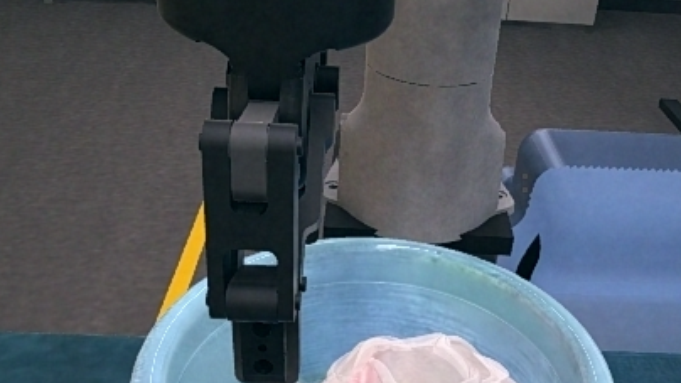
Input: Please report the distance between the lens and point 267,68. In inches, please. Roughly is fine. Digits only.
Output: 9
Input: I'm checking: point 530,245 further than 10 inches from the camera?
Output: yes
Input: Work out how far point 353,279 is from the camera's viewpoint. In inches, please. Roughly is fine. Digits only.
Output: 20
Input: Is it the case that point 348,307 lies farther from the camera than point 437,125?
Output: no
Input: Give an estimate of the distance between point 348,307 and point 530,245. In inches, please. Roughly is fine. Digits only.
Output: 12
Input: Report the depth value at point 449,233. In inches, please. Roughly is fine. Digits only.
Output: 26
